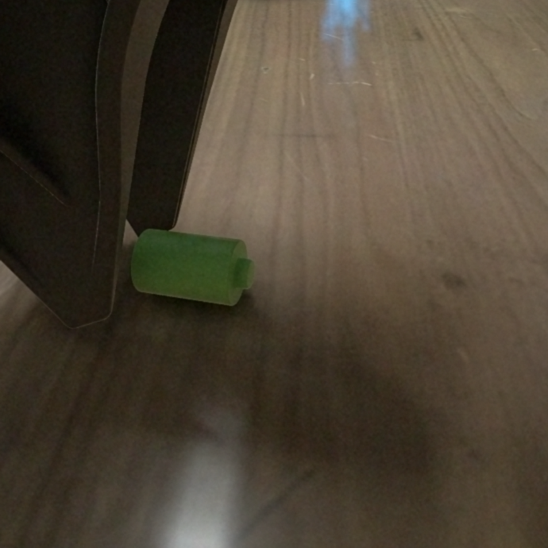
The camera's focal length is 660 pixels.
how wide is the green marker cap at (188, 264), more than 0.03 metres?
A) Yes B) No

B

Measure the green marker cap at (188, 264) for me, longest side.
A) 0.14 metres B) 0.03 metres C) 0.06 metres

B

